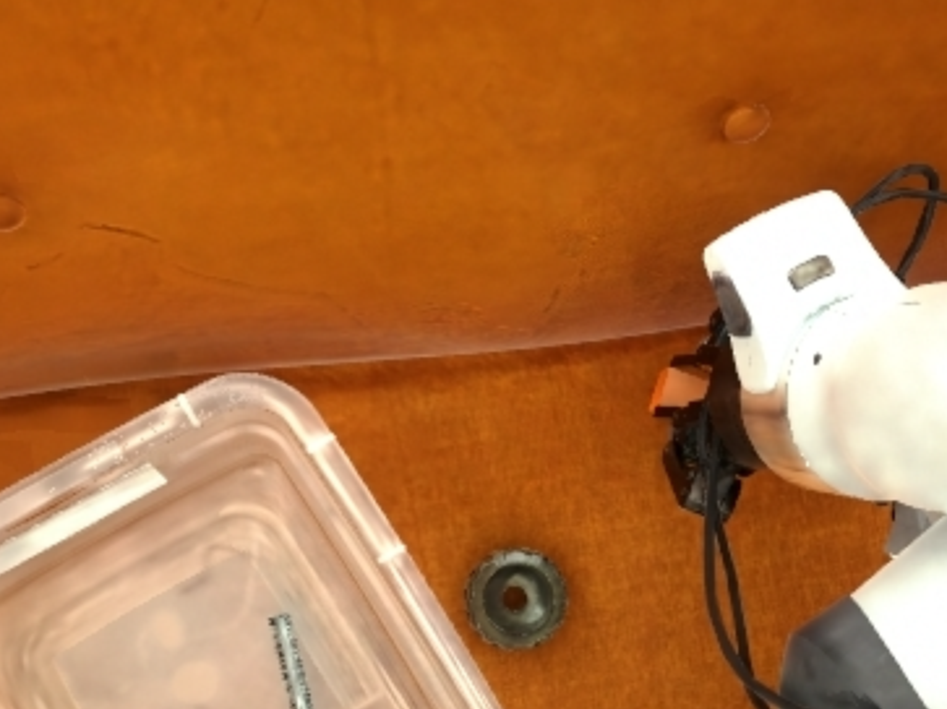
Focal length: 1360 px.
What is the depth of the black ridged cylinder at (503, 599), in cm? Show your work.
True span ≈ 6.2 cm
Edges: (461, 599), (568, 599)
Span in the image = 568 - 461 = 107 px
Distance from the camera = focal length · true span / span in the image = 1360 · 6.2 / 107 = 78.8 cm
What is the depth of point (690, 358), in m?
0.762
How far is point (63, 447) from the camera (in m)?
0.808
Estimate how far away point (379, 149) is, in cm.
61.3
